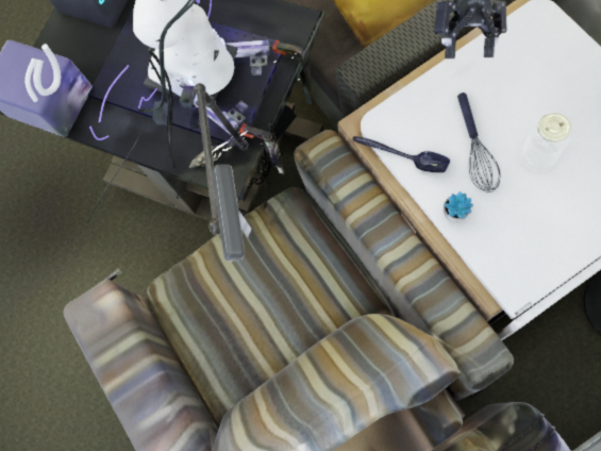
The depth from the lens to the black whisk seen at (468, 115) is 1.67 m.
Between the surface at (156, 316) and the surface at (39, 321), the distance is 0.72 m.
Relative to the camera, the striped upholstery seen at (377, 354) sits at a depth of 1.54 m.
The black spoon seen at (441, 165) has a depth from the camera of 1.65 m.
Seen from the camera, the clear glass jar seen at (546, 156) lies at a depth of 1.54 m.
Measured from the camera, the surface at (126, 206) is 2.49 m away.
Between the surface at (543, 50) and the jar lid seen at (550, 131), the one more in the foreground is the jar lid seen at (550, 131).
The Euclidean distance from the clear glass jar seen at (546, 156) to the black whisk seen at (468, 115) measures 0.22 m.
